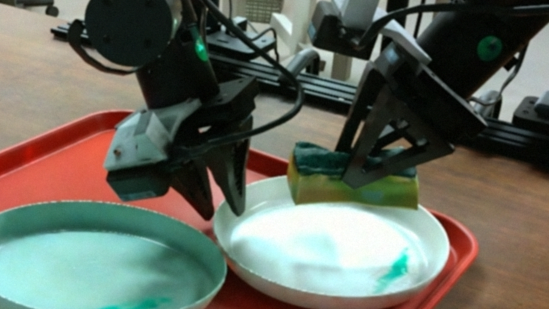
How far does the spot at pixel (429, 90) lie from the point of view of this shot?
0.569 m
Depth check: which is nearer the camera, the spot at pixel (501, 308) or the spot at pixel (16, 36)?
the spot at pixel (501, 308)
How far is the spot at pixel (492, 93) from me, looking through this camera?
0.925 m
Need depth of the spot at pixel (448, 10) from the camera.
0.527 m
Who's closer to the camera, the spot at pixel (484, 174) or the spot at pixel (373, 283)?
the spot at pixel (373, 283)
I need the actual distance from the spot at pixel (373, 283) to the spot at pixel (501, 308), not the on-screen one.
0.095 m
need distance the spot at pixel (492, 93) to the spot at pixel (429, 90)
0.380 m
